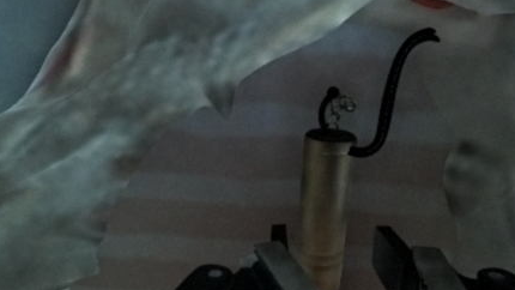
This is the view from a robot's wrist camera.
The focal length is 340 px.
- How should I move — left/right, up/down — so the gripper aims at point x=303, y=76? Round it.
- left 1 centimetre and up 8 centimetres
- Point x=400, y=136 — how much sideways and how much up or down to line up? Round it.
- right 4 centimetres and up 5 centimetres
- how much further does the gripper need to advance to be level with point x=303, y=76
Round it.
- 2 centimetres
